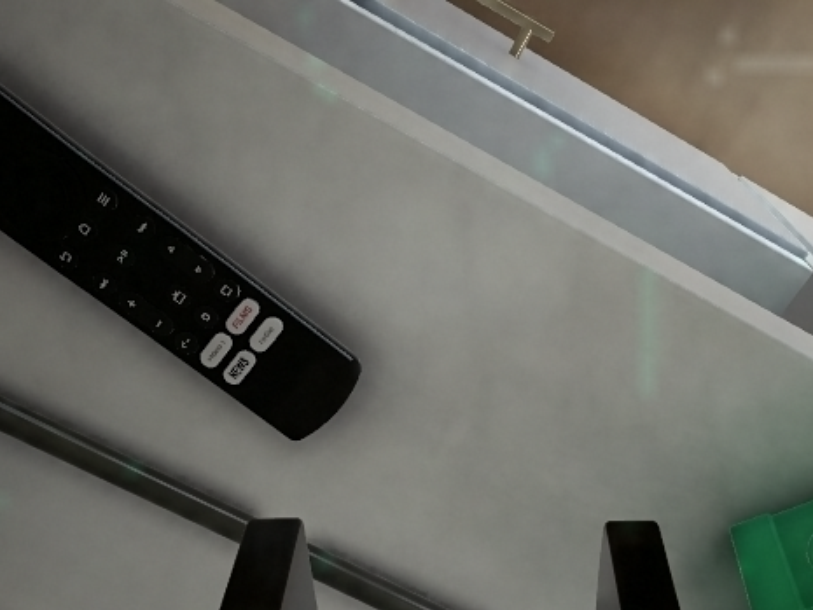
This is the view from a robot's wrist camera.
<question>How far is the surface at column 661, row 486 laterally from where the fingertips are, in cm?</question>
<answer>right 6.7</answer>
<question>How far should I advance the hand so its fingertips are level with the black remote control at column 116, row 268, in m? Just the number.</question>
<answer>0.140</answer>
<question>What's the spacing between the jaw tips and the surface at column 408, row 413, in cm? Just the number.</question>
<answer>16.8</answer>
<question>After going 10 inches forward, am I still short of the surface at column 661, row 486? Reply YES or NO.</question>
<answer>NO</answer>
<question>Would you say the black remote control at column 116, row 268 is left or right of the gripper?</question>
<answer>left</answer>
